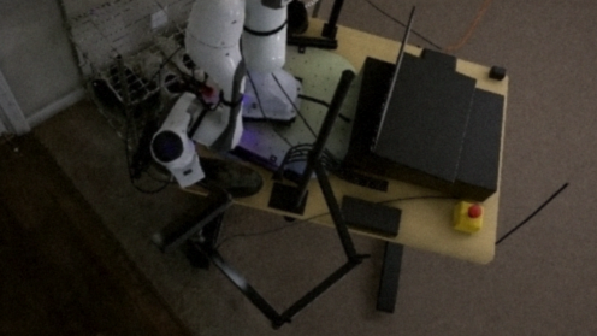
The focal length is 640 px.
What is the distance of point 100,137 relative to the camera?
2.823 meters

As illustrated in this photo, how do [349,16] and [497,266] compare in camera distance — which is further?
[349,16]

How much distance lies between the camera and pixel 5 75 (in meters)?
2.409

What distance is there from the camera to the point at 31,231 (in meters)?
2.641

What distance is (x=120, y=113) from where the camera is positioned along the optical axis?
2.639 m

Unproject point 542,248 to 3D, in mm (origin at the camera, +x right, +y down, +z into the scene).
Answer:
(1149, 381, 2937)

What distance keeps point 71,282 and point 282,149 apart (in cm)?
118.8

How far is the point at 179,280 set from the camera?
2.645 m

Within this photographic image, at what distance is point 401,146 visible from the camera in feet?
5.921

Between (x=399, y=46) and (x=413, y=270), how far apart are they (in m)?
1.117

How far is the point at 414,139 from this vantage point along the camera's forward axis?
5.971ft

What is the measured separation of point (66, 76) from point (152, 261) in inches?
32.78

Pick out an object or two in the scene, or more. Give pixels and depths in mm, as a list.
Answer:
- power brick (367,216): 1834 mm
- laptop (411,129): 1830 mm
- wire shelf rack (128,100): 2240 mm

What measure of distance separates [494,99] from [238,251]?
1284mm

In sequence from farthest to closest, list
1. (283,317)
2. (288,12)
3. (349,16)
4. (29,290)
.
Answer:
(349,16)
(29,290)
(288,12)
(283,317)

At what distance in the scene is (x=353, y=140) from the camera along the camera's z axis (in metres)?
1.829

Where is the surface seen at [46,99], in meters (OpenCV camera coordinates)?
(-1.033, -0.285, 2.712)

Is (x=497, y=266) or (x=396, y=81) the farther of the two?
(x=497, y=266)
